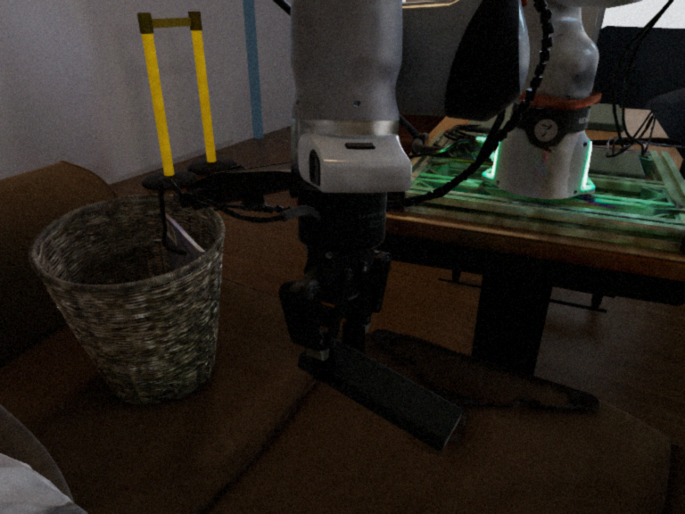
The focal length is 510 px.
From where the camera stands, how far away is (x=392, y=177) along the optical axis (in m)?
0.345

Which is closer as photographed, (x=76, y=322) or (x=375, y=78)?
(x=375, y=78)

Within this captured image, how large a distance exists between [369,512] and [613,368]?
1280 mm

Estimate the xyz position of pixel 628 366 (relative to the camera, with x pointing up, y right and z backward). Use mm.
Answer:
(-355, 929, -1659)

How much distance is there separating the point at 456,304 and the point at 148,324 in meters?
1.462

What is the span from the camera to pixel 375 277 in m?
0.505

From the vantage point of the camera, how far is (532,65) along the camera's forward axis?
0.775 m

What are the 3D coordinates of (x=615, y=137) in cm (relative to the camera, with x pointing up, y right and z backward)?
(26.9, 61.8, -115.4)

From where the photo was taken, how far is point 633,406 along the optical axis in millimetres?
1497

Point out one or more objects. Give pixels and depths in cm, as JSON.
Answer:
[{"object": "gray basket", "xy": [125, 376], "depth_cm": 78.8}, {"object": "dark rectangular block", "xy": [399, 391], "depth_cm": 44.9}]

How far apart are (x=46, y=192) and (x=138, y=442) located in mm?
606

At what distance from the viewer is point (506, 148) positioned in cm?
85.5

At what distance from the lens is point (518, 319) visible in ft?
3.049

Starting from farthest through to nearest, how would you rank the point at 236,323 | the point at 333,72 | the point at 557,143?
the point at 236,323 > the point at 557,143 > the point at 333,72

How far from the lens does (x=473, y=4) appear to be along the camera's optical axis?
406 millimetres

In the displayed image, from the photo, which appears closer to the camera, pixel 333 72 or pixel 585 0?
pixel 333 72

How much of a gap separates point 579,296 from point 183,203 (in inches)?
77.93

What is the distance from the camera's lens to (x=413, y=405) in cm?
43.8
